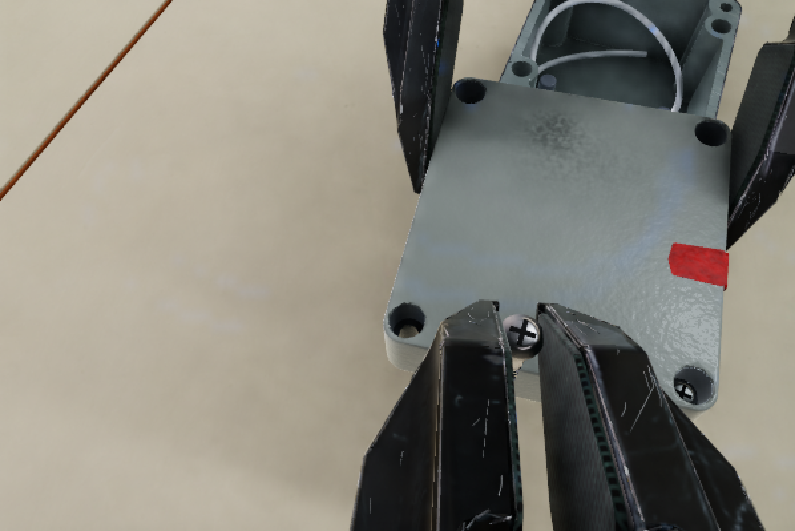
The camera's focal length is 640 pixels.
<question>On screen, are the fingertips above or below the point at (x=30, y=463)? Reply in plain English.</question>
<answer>In the picture, the fingertips are above the point at (x=30, y=463).</answer>
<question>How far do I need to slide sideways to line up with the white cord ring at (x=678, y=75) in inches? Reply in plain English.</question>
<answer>To line the gripper up with the white cord ring at (x=678, y=75), it needs to move 3.0 in to the right.</answer>
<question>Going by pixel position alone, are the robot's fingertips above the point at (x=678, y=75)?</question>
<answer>No.</answer>
